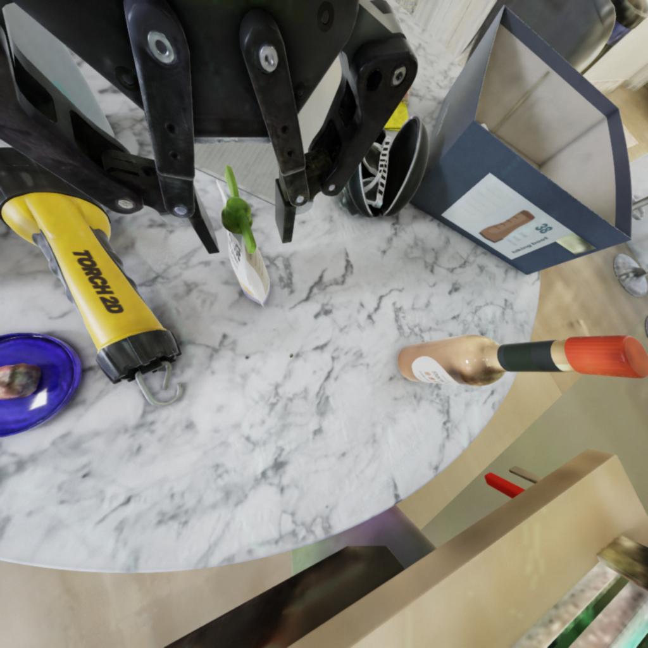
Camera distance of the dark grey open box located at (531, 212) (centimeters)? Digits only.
27.8
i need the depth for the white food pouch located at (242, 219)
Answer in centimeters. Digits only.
12.8
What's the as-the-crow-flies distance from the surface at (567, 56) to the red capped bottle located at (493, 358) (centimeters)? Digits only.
143.6
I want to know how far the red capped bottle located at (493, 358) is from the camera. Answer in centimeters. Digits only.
16.2
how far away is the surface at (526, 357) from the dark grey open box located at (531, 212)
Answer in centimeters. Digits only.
26.8
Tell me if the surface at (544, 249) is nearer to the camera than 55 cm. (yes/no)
Yes.
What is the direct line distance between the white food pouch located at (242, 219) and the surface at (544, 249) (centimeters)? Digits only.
44.5
